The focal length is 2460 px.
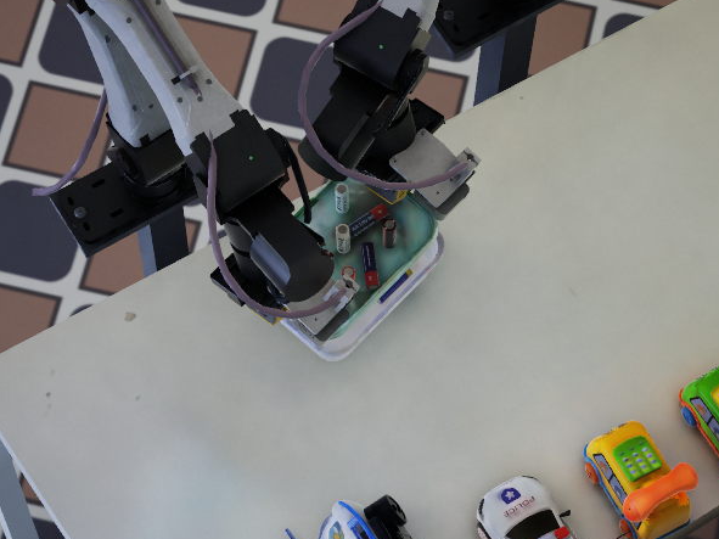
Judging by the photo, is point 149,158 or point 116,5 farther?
point 149,158

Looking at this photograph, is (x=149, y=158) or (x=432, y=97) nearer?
(x=149, y=158)

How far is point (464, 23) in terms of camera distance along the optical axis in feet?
8.84

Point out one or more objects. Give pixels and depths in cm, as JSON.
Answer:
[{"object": "yellow toy phone", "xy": [647, 471], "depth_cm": 243.1}, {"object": "battery", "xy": [365, 253], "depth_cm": 250.4}]

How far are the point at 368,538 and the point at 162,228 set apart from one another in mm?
479

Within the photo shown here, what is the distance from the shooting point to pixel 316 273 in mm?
2296

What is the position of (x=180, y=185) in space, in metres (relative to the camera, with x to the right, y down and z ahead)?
(-0.189, -0.089, 2.602)

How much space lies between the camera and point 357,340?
2.50 m

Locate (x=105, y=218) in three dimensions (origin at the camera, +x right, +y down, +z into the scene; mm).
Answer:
(-268, -54, 2593)

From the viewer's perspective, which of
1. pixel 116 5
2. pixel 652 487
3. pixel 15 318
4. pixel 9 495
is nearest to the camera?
pixel 116 5

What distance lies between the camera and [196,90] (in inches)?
88.49

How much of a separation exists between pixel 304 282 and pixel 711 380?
458 mm

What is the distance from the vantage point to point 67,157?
3.48 metres

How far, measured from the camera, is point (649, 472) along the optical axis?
2.43 metres

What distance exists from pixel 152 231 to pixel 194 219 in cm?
75.9

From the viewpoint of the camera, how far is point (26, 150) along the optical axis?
3.48m

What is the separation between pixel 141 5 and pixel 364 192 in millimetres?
406

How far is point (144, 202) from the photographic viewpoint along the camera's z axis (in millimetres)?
2601
